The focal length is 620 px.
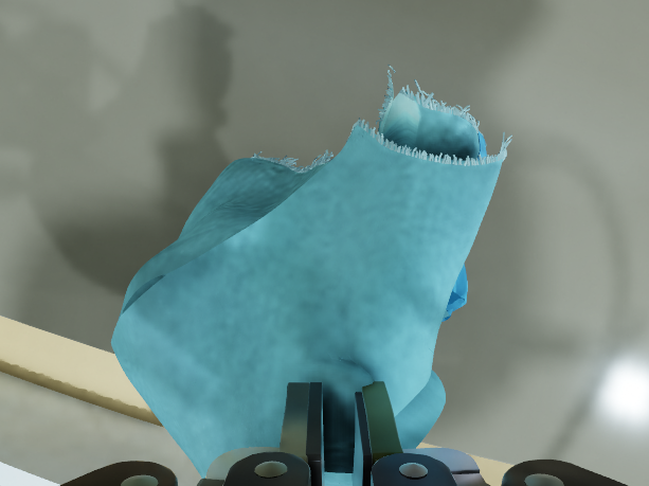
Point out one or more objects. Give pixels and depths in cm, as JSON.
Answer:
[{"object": "blue towel", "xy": [407, 192], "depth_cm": 13.6}]

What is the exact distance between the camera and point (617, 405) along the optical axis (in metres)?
0.28

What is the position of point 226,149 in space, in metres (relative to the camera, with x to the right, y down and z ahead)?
(-0.044, -0.042, 0.271)

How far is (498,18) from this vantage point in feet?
0.87

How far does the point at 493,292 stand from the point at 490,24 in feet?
0.41

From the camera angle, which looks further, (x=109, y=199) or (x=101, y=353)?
(x=101, y=353)

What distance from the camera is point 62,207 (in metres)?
0.27

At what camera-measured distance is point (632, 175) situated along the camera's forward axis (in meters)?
0.27

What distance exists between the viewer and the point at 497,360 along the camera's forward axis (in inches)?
11.06

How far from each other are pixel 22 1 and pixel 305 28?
14.0 centimetres

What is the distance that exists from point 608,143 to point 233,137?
175mm

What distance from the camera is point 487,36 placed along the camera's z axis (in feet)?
0.87

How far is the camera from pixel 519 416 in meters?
0.28

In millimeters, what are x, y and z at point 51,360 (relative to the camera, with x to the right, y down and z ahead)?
(-224, 93, 463)

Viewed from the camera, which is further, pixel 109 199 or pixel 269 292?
pixel 109 199

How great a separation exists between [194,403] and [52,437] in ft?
0.99

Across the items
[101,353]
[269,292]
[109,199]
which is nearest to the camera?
[269,292]

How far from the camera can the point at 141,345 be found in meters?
0.16
